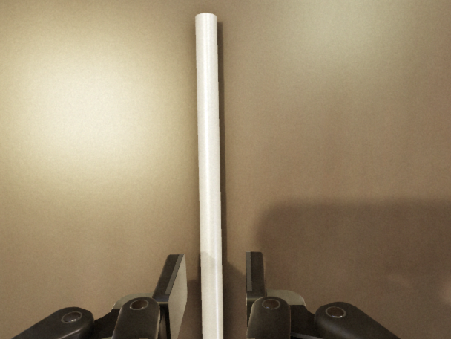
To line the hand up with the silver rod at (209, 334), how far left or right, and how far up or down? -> 4 millimetres to the left; 33 millimetres down
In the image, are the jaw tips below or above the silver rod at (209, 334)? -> above
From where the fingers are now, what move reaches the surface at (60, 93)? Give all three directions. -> 75 millimetres to the left; 74 millimetres up; 37 millimetres forward
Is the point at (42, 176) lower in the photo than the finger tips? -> no
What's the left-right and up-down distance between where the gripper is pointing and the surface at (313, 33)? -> 44 millimetres to the right; 101 millimetres up
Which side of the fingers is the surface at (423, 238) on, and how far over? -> 97 millimetres to the right
